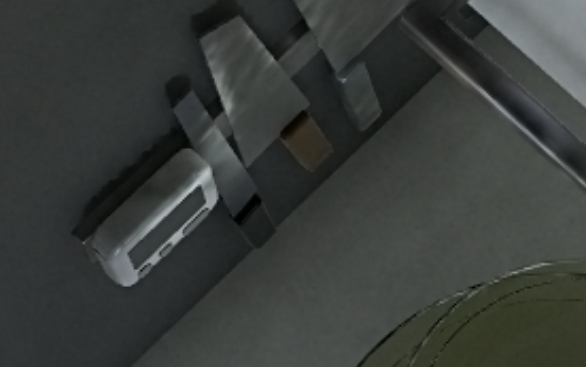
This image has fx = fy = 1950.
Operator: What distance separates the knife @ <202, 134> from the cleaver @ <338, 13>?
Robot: 101 mm
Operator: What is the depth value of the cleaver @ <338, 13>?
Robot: 1047 mm
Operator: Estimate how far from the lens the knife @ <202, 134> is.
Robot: 1018 mm
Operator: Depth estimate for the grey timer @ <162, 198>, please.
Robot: 998 mm
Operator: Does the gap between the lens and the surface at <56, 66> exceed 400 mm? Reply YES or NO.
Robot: YES
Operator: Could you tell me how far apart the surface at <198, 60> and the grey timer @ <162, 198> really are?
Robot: 76 mm
